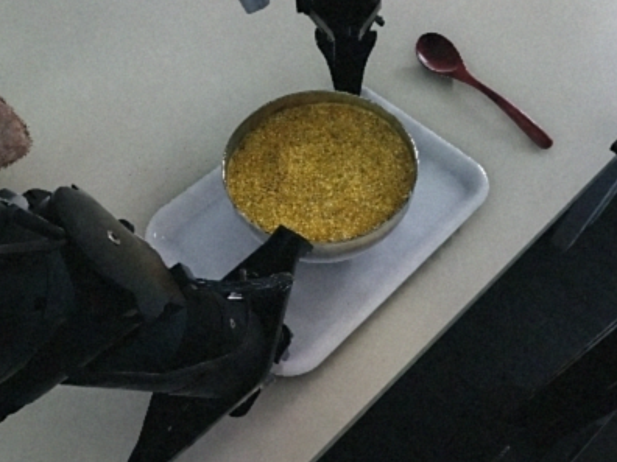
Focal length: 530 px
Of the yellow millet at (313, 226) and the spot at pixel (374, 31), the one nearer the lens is the yellow millet at (313, 226).
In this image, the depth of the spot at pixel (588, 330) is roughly 1155 mm.
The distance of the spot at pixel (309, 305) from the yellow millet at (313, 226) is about 70 mm.
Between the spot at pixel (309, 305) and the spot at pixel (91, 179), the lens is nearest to the spot at pixel (309, 305).
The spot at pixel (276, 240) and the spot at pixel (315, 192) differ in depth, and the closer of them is the spot at pixel (276, 240).
